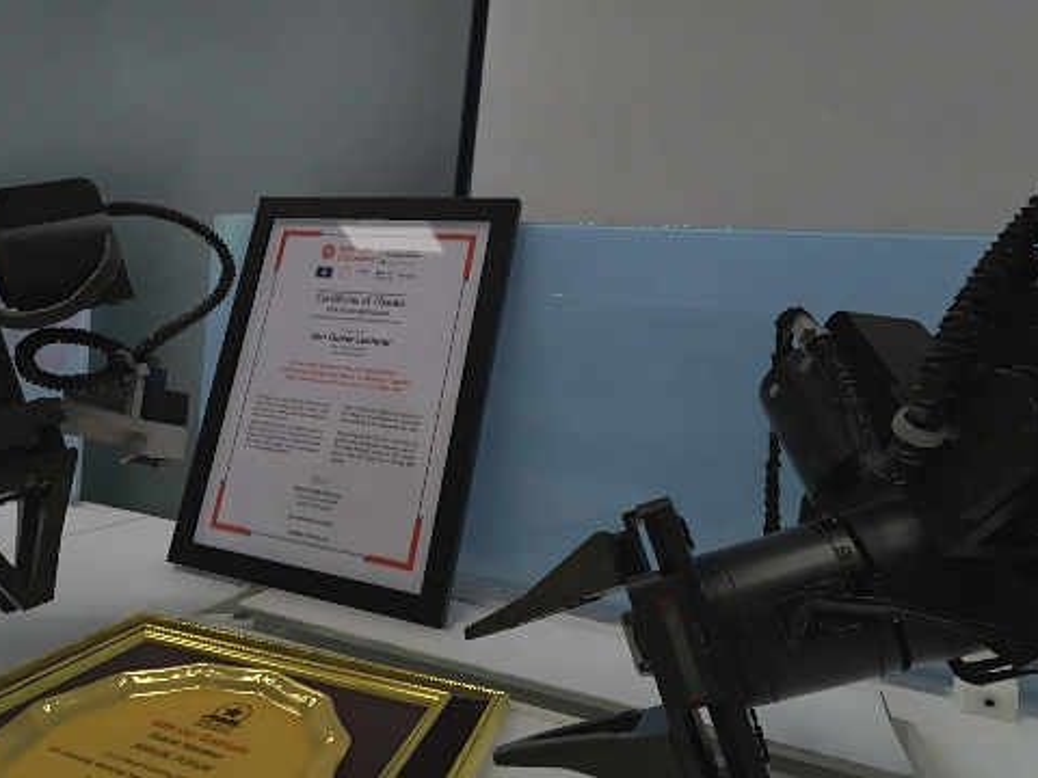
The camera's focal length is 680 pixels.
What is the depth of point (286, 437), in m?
0.56
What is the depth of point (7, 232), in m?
0.36
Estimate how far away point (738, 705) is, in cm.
22.4
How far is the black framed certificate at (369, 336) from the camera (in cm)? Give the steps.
Real size ~ 33.2 cm
Edge pixels: (305, 596), (405, 196)
Size in pixels = sqrt((405 - 305)**2 + (596 - 196)**2) = 412 px
Depth = focal length * real size / size in pixels = 680 * 33.2 / 412 = 54.8 cm
